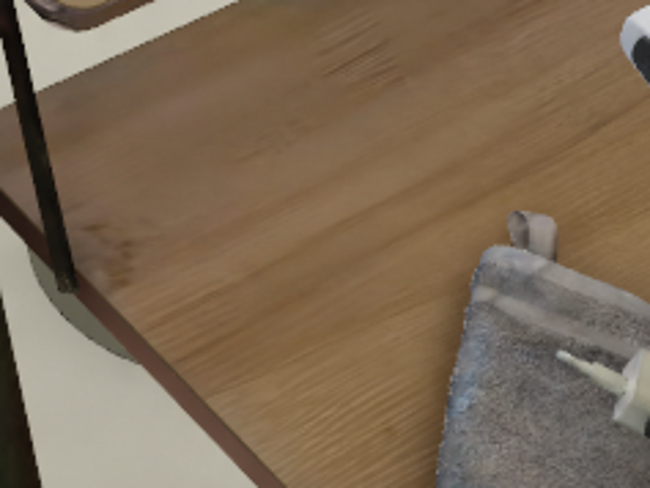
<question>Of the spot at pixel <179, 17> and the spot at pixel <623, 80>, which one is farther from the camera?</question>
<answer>spot at pixel <179, 17></answer>
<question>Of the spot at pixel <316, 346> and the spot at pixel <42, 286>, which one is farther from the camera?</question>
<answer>spot at pixel <42, 286></answer>
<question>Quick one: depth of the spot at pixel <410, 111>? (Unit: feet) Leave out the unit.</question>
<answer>7.1</answer>
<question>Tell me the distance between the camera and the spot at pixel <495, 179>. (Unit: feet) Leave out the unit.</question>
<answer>7.1</answer>
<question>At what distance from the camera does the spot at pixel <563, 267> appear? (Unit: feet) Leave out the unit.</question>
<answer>6.9</answer>
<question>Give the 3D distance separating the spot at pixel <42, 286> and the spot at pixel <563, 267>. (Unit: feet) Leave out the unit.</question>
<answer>3.1</answer>
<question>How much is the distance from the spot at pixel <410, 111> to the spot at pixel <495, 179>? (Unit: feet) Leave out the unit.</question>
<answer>0.2</answer>
